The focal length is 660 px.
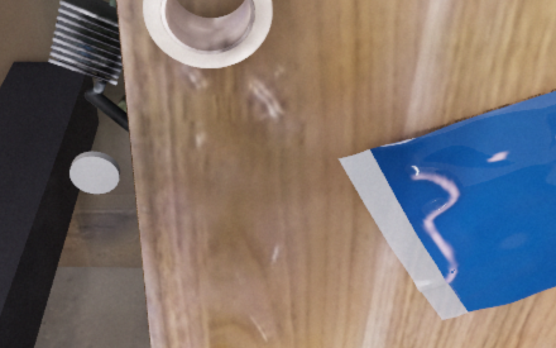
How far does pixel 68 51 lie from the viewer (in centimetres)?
79.6

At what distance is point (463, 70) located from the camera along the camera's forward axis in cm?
24.5

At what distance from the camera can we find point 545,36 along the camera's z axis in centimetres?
23.7

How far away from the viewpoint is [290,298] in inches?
12.71

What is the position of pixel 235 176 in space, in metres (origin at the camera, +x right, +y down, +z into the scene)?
(-0.018, 0.001, 0.272)

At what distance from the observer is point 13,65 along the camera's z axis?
1.192m

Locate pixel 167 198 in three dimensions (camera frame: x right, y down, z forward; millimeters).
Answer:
(-46, 10, 278)

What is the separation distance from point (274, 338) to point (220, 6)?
0.604 ft

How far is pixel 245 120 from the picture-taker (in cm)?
25.5

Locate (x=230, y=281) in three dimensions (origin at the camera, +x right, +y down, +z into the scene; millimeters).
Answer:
(-22, 49, 313)

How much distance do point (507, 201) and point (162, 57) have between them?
15.5 cm

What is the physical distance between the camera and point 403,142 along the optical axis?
0.261m

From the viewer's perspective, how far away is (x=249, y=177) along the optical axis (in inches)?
10.76

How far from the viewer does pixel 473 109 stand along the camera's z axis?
0.842ft
